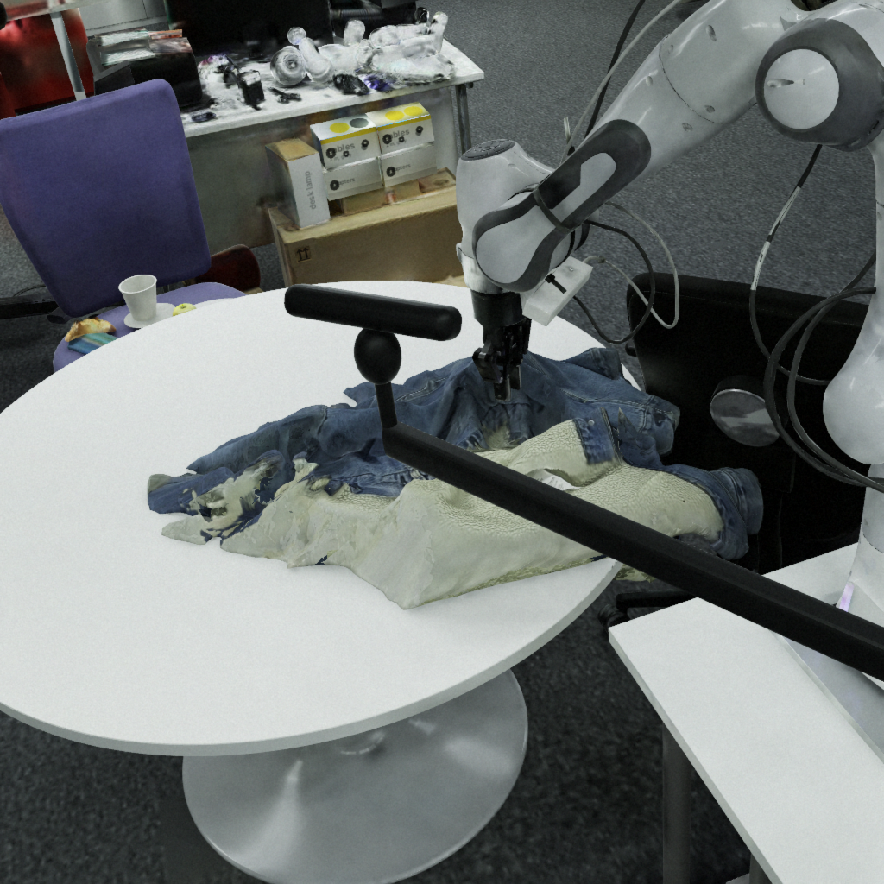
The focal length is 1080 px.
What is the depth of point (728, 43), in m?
1.012
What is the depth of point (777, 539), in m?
1.812
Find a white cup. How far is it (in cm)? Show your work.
Pixel: (141, 299)
Edge pixels: (138, 275), (138, 320)
Size in pixels = 320 − 275 = 45 px
Real size ≈ 11.1 cm
Distance from the camera = focal length × real size / size in pixels = 1080 × 11.1 / 45 = 266.4 cm
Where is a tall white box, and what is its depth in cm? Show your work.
Pixel: (298, 183)
Edge pixels: (289, 137), (307, 226)
Size in pixels = √((307 − 289)² + (226 − 137)²) = 91 px
Real size ≈ 28.8 cm
Distance from the camera = focal length × real size / size in pixels = 1080 × 28.8 / 91 = 341.8 cm
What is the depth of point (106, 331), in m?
2.584
